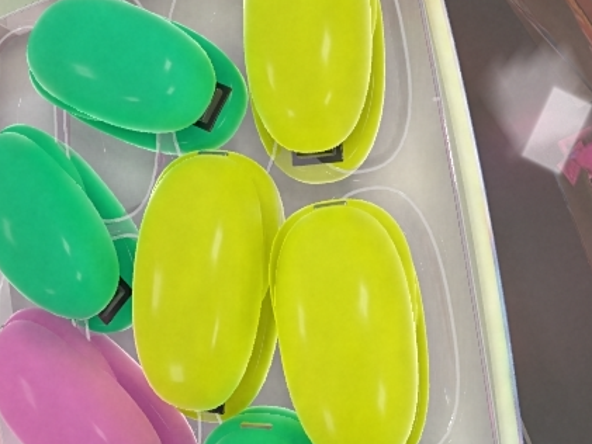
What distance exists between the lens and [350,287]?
0.343 ft

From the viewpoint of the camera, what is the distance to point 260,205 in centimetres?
11.9

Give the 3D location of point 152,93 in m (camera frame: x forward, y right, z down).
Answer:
(0.117, -0.030, -0.026)

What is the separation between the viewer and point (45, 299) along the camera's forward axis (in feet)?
0.390

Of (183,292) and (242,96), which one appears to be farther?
(242,96)

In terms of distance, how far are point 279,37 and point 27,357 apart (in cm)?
8.5

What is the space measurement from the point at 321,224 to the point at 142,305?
0.126ft

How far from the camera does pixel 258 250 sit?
116 millimetres

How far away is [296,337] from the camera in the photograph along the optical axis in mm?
106

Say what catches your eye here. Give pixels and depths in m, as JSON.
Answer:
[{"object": "yellow oval case", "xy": [317, 302], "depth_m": 0.105}, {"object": "pink oval block", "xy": [61, 419], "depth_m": 0.114}]

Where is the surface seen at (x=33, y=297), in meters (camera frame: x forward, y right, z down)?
(0.120, -0.058, 0.015)

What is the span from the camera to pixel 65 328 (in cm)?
12.9

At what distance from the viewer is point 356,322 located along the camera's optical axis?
0.338 feet

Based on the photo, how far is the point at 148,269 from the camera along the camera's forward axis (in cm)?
11.3

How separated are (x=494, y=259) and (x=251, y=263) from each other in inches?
1.81

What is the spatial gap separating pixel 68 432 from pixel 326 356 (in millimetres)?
59
